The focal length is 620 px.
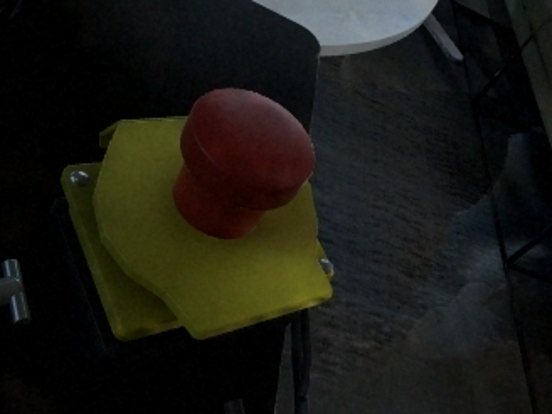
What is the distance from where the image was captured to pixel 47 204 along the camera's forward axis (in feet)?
0.782

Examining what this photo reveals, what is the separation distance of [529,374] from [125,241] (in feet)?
5.345

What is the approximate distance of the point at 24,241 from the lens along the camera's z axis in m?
0.225

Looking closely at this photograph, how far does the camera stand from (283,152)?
0.174 m

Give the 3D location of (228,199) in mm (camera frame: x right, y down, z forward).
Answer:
(-13, -2, 170)

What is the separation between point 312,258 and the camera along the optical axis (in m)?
0.202

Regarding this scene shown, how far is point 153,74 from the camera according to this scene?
30.9 centimetres

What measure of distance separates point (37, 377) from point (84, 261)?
0.039 m

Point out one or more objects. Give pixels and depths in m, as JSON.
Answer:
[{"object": "stop button", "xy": [177, 236], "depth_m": 0.184}]

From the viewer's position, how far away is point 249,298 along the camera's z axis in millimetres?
182

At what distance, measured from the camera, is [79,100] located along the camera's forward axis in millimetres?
278

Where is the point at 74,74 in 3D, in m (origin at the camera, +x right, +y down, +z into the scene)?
(-0.091, -0.060, 0.286)

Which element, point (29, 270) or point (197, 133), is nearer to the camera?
point (197, 133)

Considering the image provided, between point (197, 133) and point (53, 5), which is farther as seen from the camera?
point (53, 5)

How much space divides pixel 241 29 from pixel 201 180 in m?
0.220

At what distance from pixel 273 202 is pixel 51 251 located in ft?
0.289

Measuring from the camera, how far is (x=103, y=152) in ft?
0.871

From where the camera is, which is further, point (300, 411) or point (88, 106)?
point (88, 106)
